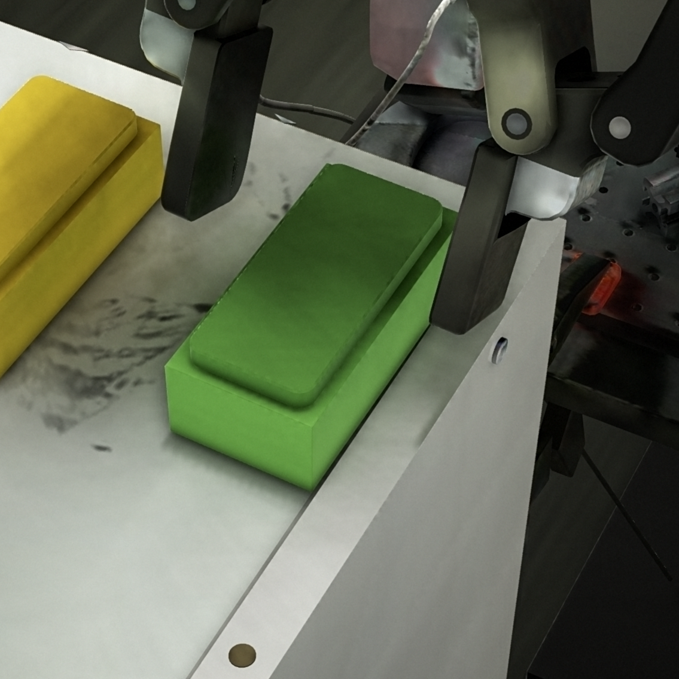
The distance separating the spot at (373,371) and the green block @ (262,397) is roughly 27 millimeters.
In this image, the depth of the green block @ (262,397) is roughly 393 millimeters.
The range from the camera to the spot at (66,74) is 484 millimeters.
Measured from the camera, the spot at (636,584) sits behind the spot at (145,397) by 1432 millimeters.
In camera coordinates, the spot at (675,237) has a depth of 1152 millimeters.
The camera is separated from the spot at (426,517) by 433 millimeters.
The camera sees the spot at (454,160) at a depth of 1209 millimeters.
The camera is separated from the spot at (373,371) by 409 millimeters.
